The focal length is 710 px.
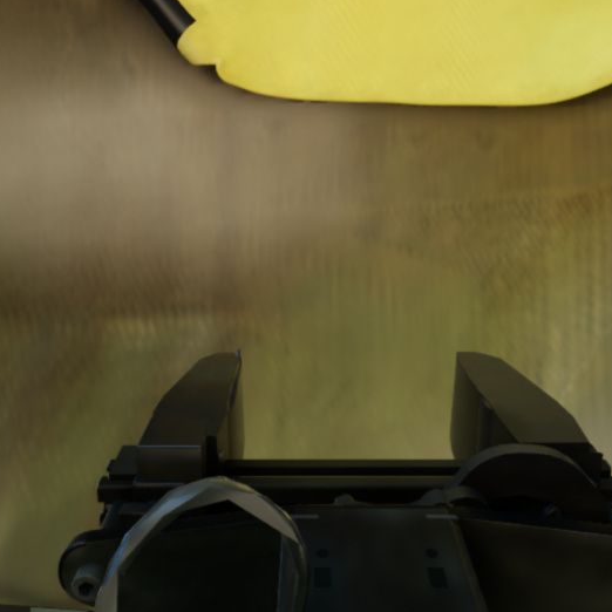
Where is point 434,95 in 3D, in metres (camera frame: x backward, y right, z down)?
(-0.263, 0.049, -0.080)

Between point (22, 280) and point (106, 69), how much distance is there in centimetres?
9.3

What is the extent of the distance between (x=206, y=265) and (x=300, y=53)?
9.1 centimetres

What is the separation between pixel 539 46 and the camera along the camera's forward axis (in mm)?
258

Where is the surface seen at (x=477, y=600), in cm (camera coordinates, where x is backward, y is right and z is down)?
(-9.8, 2.3, 4.0)

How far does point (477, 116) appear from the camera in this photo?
0.864 feet

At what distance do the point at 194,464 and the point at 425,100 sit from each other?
18.4 cm

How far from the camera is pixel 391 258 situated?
0.871ft

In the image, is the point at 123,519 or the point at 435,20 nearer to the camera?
the point at 123,519

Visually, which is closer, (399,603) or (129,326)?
(399,603)

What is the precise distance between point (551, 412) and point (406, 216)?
136 millimetres

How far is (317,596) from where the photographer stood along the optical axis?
0.098 m

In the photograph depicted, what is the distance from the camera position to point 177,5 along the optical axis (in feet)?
0.877

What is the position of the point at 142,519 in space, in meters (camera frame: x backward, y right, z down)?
(-0.075, -0.017, 0.022)

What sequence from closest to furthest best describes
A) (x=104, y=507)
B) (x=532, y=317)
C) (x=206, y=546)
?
1. (x=206, y=546)
2. (x=104, y=507)
3. (x=532, y=317)

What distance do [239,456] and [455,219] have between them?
0.139 metres

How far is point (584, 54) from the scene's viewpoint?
0.833 feet

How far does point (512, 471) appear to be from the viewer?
12.3 cm

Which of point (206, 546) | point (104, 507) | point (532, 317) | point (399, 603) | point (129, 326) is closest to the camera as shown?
point (399, 603)

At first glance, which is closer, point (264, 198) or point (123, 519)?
point (123, 519)

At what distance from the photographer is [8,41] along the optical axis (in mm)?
293

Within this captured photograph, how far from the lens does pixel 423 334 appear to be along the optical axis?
26.2 cm

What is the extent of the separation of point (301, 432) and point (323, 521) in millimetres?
153
